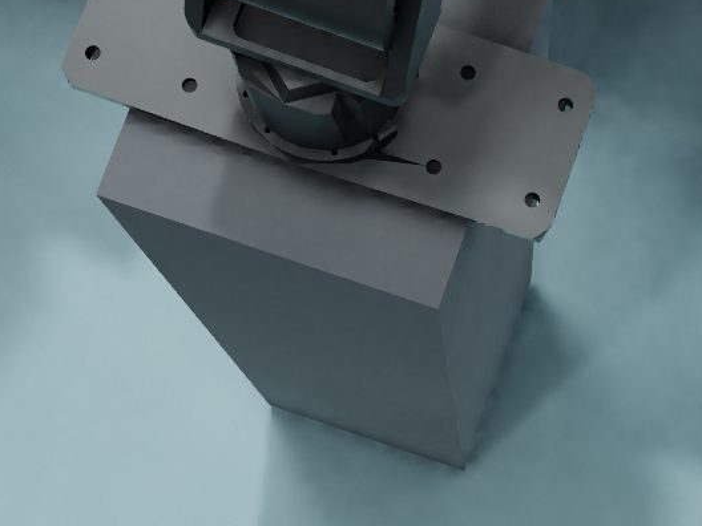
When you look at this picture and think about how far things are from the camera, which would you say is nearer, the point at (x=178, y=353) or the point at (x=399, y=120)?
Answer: the point at (x=399, y=120)
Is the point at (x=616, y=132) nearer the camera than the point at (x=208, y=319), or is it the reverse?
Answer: the point at (x=208, y=319)
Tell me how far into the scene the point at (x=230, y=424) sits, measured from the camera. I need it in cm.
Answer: 133.7 centimeters
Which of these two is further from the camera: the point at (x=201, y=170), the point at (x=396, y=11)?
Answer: the point at (x=201, y=170)
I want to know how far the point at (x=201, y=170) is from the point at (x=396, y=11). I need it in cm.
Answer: 14.0 centimeters
